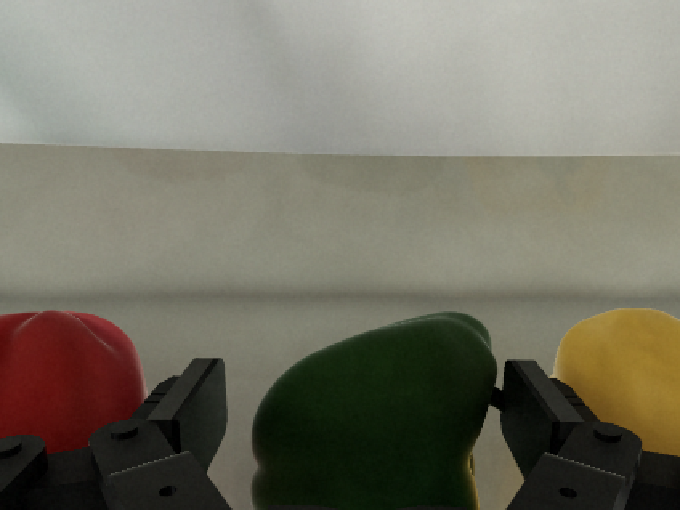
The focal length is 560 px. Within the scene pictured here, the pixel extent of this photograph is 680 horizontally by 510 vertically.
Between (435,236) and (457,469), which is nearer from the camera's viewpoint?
(457,469)

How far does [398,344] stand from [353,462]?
29 mm

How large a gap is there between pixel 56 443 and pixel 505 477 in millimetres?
128

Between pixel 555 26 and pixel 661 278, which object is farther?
pixel 661 278

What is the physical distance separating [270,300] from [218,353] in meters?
0.031

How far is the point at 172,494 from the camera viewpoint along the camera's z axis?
0.077 meters

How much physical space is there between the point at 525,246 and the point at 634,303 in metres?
0.056

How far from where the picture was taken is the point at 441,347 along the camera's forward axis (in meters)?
0.130

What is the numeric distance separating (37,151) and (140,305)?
0.069 metres

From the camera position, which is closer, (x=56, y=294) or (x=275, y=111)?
(x=275, y=111)

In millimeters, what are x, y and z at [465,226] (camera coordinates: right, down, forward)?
(46, -10, 201)

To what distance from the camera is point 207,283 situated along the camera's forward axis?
8.83 inches

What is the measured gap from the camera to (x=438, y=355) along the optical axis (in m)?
0.128

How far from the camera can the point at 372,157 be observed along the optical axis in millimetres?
182

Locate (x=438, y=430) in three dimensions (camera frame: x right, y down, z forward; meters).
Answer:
(0.022, 0.039, 0.119)

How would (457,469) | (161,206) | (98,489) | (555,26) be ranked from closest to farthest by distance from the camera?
(555,26)
(98,489)
(457,469)
(161,206)

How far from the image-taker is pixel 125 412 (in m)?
0.138

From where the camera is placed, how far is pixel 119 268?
0.220m

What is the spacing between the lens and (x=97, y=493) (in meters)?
0.099

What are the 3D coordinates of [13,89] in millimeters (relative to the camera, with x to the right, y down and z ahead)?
(-26, -13, 47)

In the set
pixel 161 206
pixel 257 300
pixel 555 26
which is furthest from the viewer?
pixel 257 300

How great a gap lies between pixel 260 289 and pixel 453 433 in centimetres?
12.2

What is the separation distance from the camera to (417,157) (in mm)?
182
